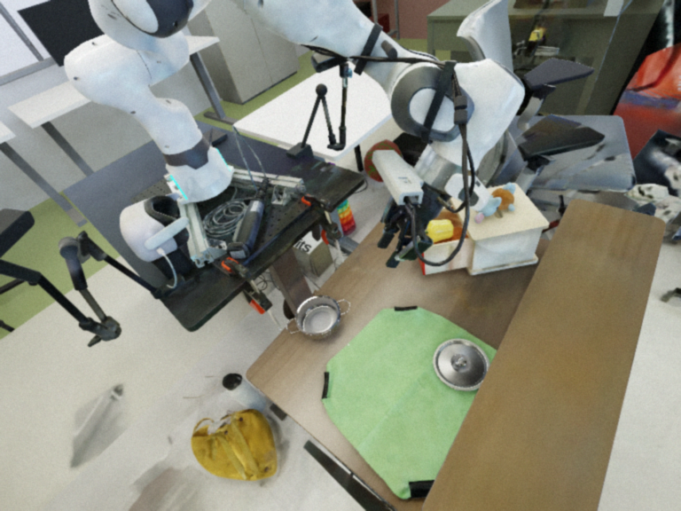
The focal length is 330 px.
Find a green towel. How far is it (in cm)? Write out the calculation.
Location: (376, 376)
Opposite edges: (363, 458), (433, 313)
Size in pixels = √((433 − 363)² + (458 − 313)²) = 161 px
Actual size ≈ 29.7 cm
Depth = focal length × actual size / size in pixels = 330 × 29.7 / 161 = 60.9 cm
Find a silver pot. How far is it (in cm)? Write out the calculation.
Location: (315, 322)
Opposite edges: (300, 304), (336, 329)
Size in pixels = √((336 − 300)² + (329 − 304)²) = 44 px
Actual size ≈ 9.9 cm
Depth = focal length × actual size / size in pixels = 330 × 9.9 / 44 = 74.2 cm
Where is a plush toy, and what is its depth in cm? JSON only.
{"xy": [505, 198], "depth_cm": 66.6}
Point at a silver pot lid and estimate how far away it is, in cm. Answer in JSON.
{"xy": [452, 367], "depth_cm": 58.9}
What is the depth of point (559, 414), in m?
0.41
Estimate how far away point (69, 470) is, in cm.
130.5
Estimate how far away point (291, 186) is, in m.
0.87
